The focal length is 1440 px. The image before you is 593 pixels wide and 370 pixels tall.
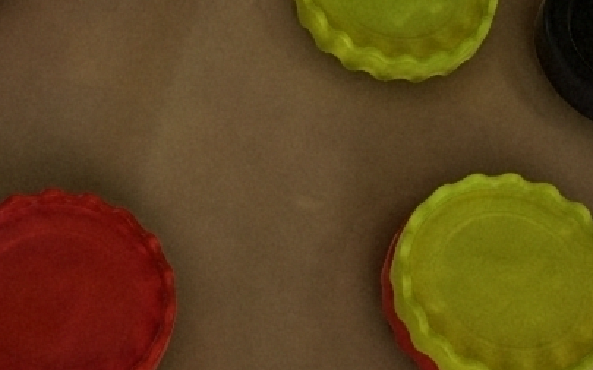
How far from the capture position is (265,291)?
0.198 meters

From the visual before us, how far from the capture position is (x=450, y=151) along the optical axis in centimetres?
21.5

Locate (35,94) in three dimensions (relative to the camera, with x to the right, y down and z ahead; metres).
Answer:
(-0.038, -0.013, 0.207)

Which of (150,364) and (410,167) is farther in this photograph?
(410,167)

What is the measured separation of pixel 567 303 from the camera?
0.638 feet

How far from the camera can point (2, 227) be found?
7.51 inches

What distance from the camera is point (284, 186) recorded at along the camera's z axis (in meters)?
0.207

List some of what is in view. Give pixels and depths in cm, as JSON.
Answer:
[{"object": "red disc", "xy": [18, 288], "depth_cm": 18.7}, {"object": "yellow circle", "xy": [514, 262], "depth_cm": 19.6}]

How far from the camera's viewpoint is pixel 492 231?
19.8 cm

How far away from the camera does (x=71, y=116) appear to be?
206mm

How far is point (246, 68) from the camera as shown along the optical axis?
8.51 inches

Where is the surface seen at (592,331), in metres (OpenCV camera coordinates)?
(0.039, 0.019, 0.193)

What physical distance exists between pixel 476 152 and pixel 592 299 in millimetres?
32

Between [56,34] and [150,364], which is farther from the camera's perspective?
[56,34]

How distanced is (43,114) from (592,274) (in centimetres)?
8.0

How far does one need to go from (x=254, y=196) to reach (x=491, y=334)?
3.9 cm
